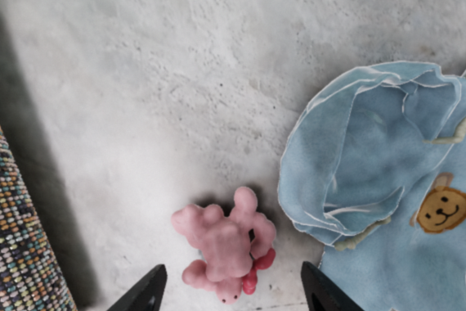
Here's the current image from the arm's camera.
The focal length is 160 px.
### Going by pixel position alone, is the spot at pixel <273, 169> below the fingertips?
no

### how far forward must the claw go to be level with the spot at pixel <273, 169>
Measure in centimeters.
about 4.6 cm

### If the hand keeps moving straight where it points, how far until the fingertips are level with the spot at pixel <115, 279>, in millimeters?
about 19 mm

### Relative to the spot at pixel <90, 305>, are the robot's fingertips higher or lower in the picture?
higher

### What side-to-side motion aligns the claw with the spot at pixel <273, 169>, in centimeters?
2.9 cm right

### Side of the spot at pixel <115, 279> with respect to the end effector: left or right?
left

